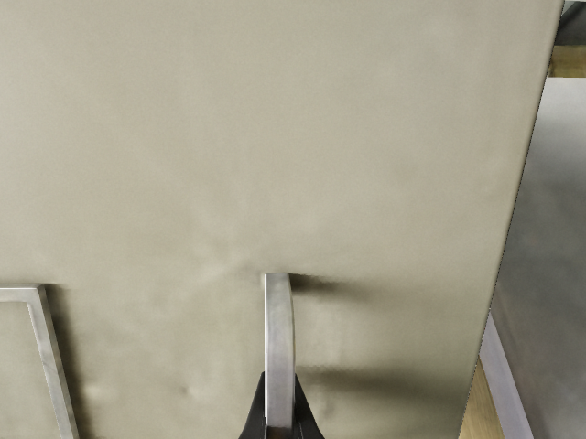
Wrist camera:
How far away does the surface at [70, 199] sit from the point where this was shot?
86 mm
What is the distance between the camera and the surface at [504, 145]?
101 mm
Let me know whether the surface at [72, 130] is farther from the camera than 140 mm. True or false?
False
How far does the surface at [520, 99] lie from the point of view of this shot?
97 mm
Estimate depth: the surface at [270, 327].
78 mm
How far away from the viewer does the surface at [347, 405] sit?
123 mm
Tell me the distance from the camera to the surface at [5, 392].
101 mm
